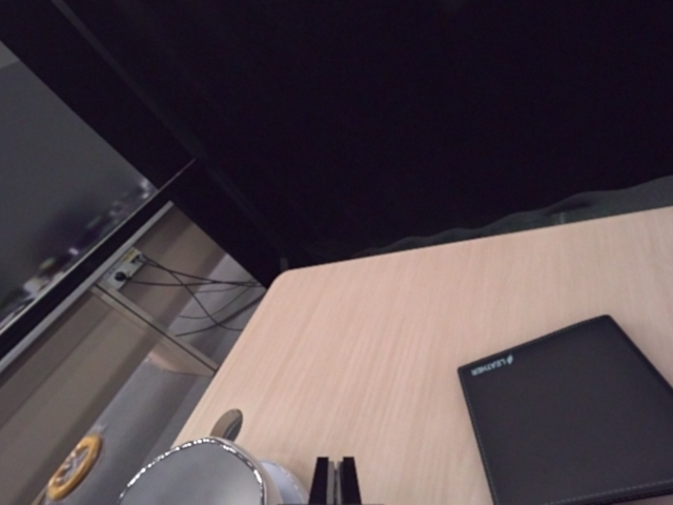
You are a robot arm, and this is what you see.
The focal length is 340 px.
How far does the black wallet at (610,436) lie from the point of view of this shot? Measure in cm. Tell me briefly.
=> I'd say 18.4cm.
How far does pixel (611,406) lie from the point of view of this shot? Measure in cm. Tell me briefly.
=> I'd say 19.3cm.
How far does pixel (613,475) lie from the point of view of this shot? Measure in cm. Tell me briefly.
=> I'd say 17.3cm.
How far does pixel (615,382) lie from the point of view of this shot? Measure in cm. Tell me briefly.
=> I'd say 20.0cm.
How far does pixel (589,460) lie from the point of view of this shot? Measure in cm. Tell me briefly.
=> I'd say 18.2cm.
